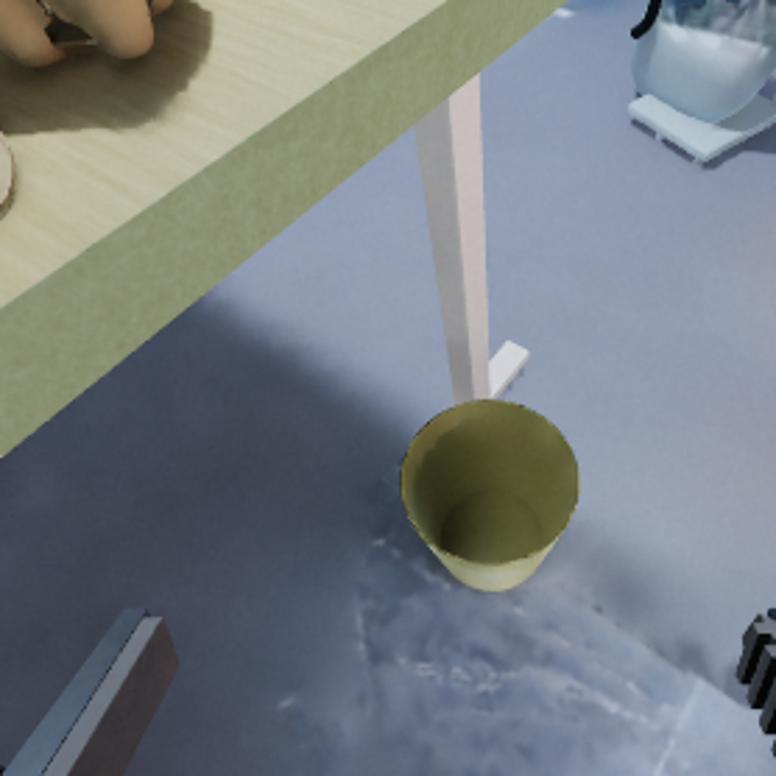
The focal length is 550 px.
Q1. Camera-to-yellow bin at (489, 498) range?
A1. 91.5cm.

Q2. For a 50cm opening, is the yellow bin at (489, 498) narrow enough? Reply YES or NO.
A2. YES.

